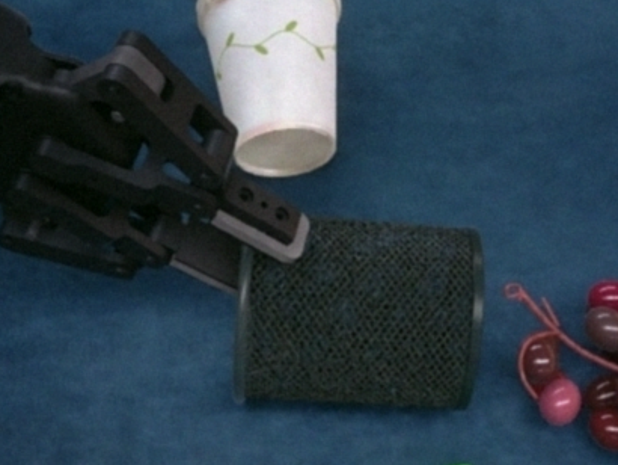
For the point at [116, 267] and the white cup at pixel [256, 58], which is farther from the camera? The white cup at pixel [256, 58].
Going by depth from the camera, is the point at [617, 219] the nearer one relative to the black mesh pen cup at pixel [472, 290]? no
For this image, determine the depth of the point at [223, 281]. 18.5 in.
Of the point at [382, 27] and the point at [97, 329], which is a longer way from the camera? The point at [382, 27], by depth.
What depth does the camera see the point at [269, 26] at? About 22.3 in from the camera.
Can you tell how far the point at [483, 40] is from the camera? Looks like 25.5 in.
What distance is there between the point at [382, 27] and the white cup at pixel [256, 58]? 4.5 in or so.
